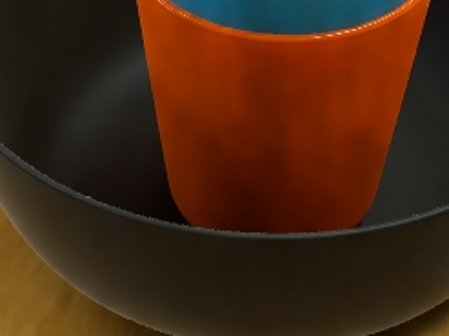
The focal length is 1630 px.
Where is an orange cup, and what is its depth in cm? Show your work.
Pixel: (219, 95)
Endpoints: (151, 80), (404, 92)
Size in the image = sqrt((404 - 151)**2 + (92 - 80)**2) = 253 px
Physical size ~ 6.4 cm
Distance = focal length * physical size / size in the image = 1630 * 6.4 / 253 = 41.2 cm
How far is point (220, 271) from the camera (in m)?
0.369
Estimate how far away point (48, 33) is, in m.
0.481
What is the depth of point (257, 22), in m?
0.375
